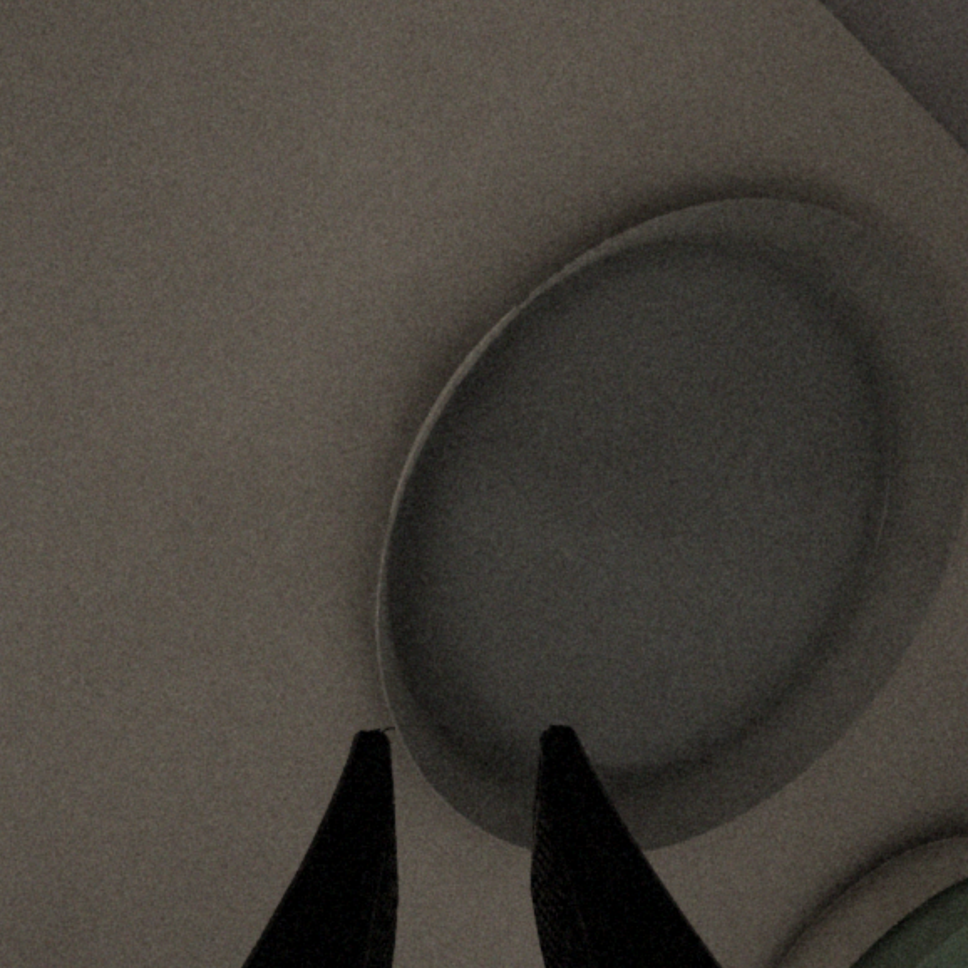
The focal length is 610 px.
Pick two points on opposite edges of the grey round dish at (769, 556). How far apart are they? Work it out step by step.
Real size ≈ 18.6 cm
Edges: (422, 778), (922, 278)
Size in pixels = √((922 - 422)² + (778 - 278)²) = 707 px
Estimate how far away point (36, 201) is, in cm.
11.3
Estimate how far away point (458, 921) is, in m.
0.198
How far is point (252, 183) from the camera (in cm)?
12.3
